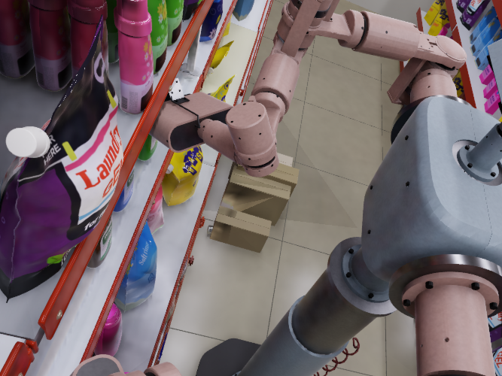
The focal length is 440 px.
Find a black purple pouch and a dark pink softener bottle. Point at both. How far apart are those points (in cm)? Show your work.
Black purple pouch: at (68, 201), depth ≈ 37.0 cm
Dark pink softener bottle: at (49, 74), depth ≈ 56.2 cm
Offset across the image ≈ 21.1 cm
Depth offset = 56.2 − 37.0 = 19.2 cm
Distance = √(offset across the image² + depth offset²) = √(21.1² + 19.2²) = 28.5 cm
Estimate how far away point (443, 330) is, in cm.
54.7
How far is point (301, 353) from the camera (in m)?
1.115
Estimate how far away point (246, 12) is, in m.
2.014
